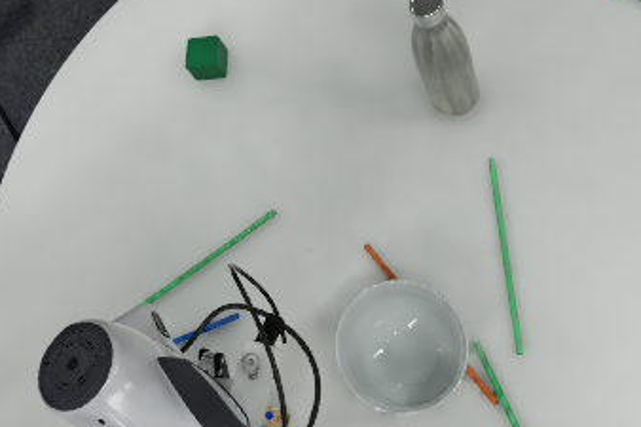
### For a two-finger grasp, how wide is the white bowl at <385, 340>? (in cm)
15.3 centimeters

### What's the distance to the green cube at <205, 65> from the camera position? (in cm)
133.0 centimeters

